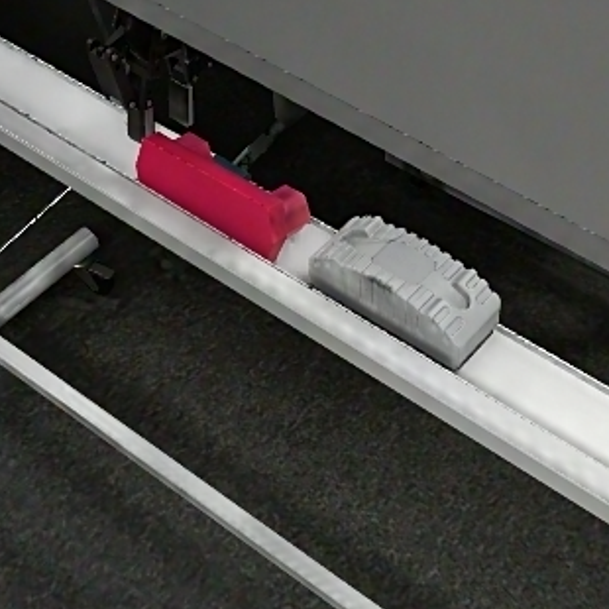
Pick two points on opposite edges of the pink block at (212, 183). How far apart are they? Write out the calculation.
Real size ≈ 14.4 cm
Edge pixels: (141, 141), (295, 233)
Size in the image = √((295 − 141)² + (233 − 141)²) = 179 px
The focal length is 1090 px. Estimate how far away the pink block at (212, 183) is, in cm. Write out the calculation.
Depth = focal length × real size / size in the image = 1090 × 14.4 / 179 = 87.7 cm
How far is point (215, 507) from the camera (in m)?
1.265
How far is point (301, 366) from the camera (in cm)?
163.3
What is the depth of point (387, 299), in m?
0.792
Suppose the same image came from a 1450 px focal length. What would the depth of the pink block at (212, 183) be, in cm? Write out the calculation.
Depth = focal length × real size / size in the image = 1450 × 14.4 / 179 = 116.6 cm
